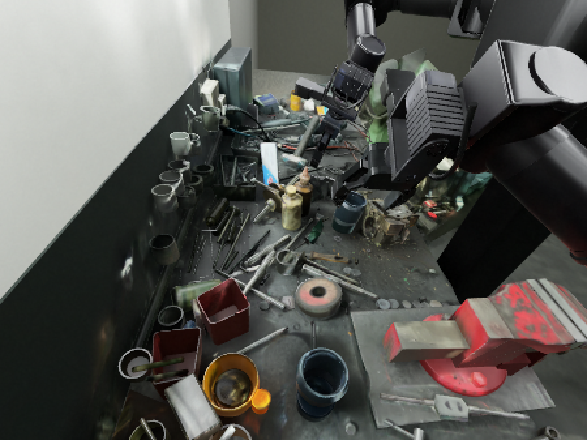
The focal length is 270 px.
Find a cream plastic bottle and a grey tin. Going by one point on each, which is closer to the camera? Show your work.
Cream plastic bottle: at (290, 210), depth ≈ 70.3 cm
Grey tin: at (201, 426), depth ≈ 34.4 cm
Depths: 34.4 < 70.3
Closer: grey tin
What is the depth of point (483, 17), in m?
0.63
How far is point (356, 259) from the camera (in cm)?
68.8
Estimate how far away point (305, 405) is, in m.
0.41
